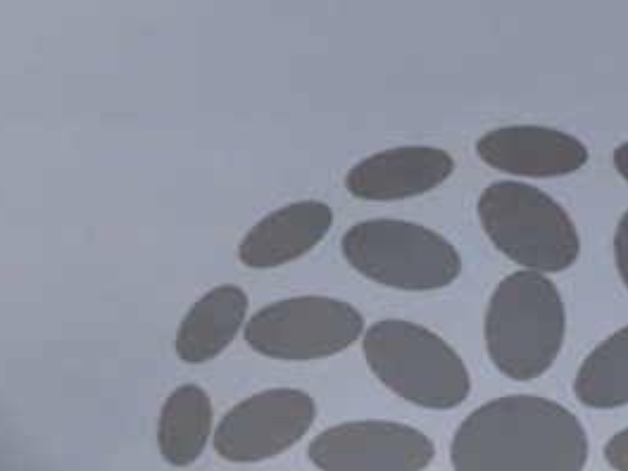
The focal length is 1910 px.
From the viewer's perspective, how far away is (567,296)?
0.242ft

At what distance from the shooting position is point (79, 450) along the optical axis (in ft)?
0.256

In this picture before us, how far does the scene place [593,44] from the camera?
6.9cm

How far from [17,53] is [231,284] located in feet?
0.040

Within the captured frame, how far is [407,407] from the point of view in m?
0.077

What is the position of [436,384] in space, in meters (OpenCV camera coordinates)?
(0.005, 0.006, 0.076)

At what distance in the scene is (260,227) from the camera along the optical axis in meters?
0.073

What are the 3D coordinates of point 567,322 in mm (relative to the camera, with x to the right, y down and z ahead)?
(10, 3, 74)

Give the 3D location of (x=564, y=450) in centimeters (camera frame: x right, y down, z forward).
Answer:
(1.0, 0.9, 7.7)

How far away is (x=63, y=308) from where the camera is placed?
75 millimetres

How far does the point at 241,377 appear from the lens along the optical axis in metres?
0.076

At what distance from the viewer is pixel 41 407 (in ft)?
0.253

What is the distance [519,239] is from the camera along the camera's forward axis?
2.86 inches

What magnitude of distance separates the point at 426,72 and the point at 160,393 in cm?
1.7
